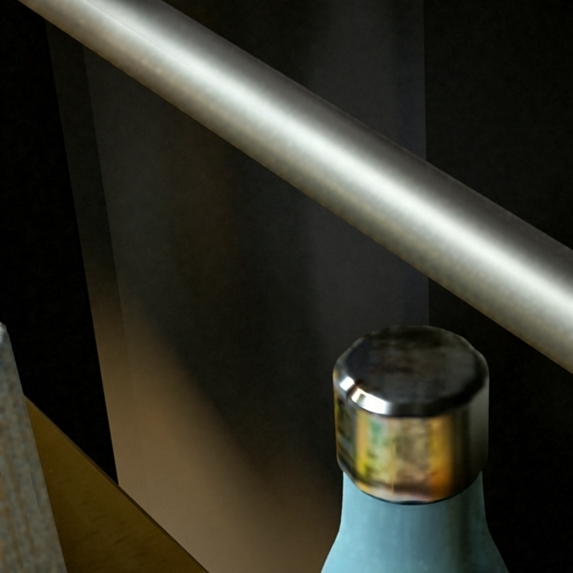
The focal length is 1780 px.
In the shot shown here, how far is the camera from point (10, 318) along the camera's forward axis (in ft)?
4.35

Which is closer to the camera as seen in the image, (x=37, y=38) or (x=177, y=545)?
(x=177, y=545)

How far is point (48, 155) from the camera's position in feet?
4.19

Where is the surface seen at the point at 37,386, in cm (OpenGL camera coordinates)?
(-19.2, -7.7, -137.3)

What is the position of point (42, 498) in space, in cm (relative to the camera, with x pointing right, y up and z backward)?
(-9.6, -8.3, -70.0)

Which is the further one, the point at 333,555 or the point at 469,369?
the point at 333,555

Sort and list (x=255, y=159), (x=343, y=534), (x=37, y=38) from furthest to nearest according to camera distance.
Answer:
(x=37, y=38), (x=255, y=159), (x=343, y=534)

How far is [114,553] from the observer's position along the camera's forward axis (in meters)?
0.79

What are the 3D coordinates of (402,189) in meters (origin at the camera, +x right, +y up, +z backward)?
(0.045, 0.037, -0.691)

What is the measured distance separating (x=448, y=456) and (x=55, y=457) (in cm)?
41.3

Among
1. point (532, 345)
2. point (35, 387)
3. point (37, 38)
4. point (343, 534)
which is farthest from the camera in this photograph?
point (35, 387)

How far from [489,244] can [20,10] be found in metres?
0.63

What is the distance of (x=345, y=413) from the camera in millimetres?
461

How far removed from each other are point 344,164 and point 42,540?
0.19m

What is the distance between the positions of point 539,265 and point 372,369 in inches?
7.79

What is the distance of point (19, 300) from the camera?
132.3cm

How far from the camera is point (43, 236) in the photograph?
1.31m

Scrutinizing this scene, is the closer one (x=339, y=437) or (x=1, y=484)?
(x=339, y=437)

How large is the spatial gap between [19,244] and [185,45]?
533mm

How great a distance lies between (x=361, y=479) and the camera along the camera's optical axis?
0.47 meters

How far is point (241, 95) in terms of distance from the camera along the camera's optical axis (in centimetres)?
76.0

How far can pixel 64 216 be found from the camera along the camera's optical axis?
4.306 ft

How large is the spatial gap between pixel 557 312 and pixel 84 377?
2.664 feet
